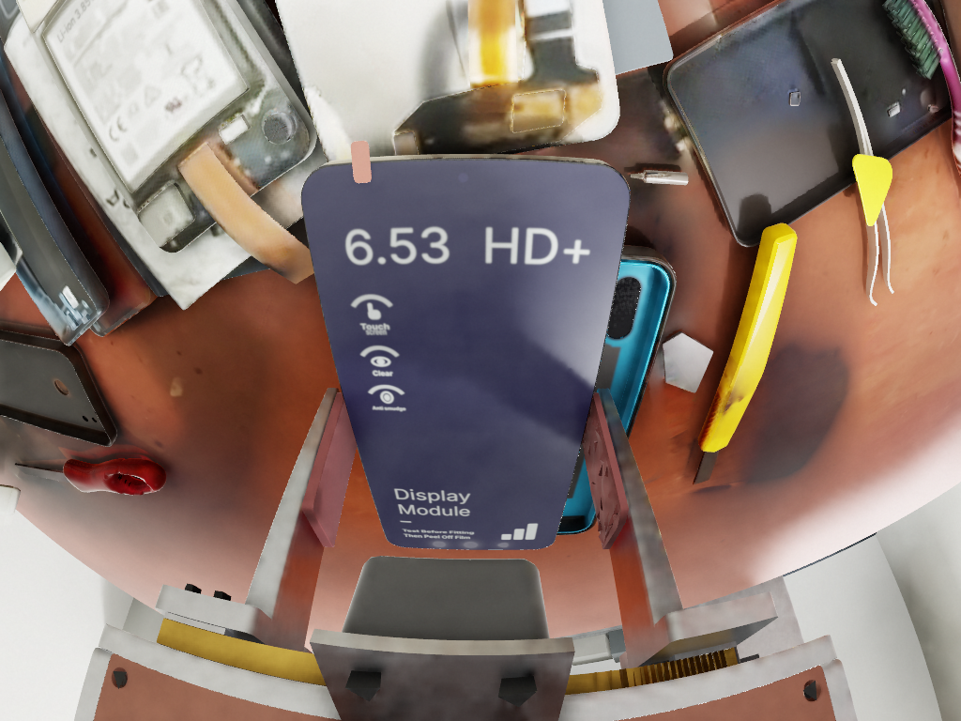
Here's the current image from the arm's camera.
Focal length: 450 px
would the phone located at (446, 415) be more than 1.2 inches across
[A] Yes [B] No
A
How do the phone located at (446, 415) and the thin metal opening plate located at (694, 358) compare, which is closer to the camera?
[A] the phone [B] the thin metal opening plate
A
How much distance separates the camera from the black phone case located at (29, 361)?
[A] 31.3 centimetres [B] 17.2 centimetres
B
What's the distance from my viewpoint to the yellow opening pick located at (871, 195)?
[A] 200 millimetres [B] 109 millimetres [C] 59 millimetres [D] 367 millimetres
B
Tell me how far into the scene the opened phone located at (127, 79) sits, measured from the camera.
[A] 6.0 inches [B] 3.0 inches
B
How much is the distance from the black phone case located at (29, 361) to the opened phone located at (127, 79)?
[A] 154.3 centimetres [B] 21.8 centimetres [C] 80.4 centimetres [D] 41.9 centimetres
B
